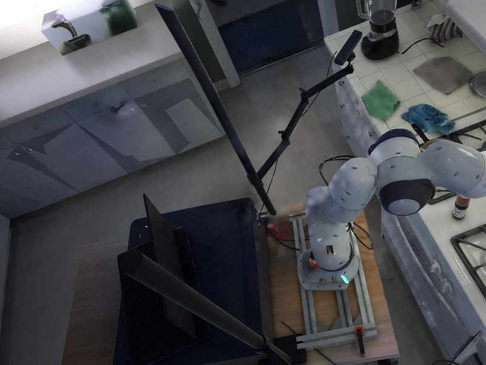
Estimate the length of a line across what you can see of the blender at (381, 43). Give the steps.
Actual size ≈ 18.3 cm
Opposite edges: (360, 45), (399, 42)
Apparent size = √((399 − 360)² + (45 − 42)²) = 39 px
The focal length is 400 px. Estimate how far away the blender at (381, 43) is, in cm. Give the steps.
Depth = focal length × actual size ÷ apparent size = 400 × 18.3 ÷ 39 = 187.7 cm
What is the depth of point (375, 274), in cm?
145.8
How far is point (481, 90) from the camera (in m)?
1.717
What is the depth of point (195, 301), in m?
0.683
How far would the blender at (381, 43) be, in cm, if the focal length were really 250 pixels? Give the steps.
Depth = focal length × actual size ÷ apparent size = 250 × 18.3 ÷ 39 = 117.3 cm
